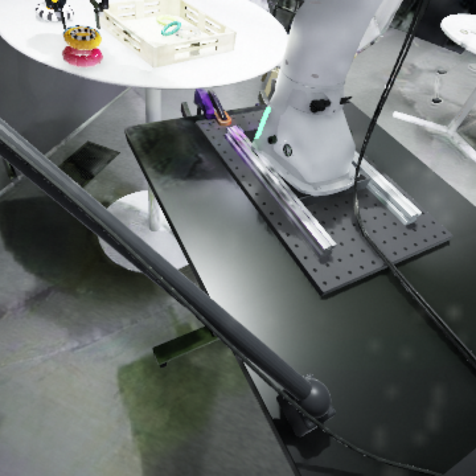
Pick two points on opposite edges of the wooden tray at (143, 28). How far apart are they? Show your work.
Real size ≈ 35.3 cm
Edge pixels: (111, 34), (236, 34)
Apparent size = 236 - 111 = 125 px
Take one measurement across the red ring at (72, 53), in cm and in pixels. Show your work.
Real size ≈ 9.3 cm
Edge pixels: (62, 56), (102, 58)
Apparent size = sqrt((102 - 62)^2 + (58 - 56)^2) = 40 px
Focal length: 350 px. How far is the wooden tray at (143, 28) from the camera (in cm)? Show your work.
Depth = focal length * real size / apparent size = 350 * 35.3 / 125 = 98.8 cm
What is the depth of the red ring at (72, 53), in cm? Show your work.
Depth = focal length * real size / apparent size = 350 * 9.3 / 40 = 81.4 cm
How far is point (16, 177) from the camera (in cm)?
206.9
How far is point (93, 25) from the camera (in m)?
1.03
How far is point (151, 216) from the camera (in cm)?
183.4
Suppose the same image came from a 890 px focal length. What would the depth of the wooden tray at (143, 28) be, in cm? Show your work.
Depth = focal length * real size / apparent size = 890 * 35.3 / 125 = 251.3 cm
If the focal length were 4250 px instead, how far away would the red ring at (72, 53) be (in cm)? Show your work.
Depth = focal length * real size / apparent size = 4250 * 9.3 / 40 = 988.1 cm
